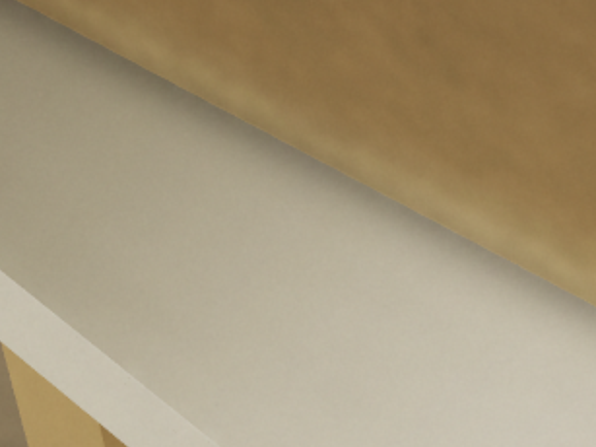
Please report the distance between the lens and the point at 412,28. -> Relative to the camera, the point at 412,28 sits at a depth of 225 millimetres.
Depth reading at the point at 230,88? -> The depth of the point at 230,88 is 256 millimetres.
What's the camera's distance to the point at 358,41? -> Relative to the camera, the point at 358,41 sits at a depth of 233 millimetres.
At what distance from the camera does the point at 292,18 appear? -> In this image, the depth of the point at 292,18 is roughly 238 millimetres.
Can you tell if the point at 501,177 is more than 570 millimetres away from the camera? (yes/no) -> no
So how far away from us is the point at 245,30 in this picture? -> Measured from the camera, the point at 245,30 is 246 millimetres away.
Tell me the distance from the camera to the point at 579,232. -> The range from the camera to the point at 579,232 is 229 millimetres.
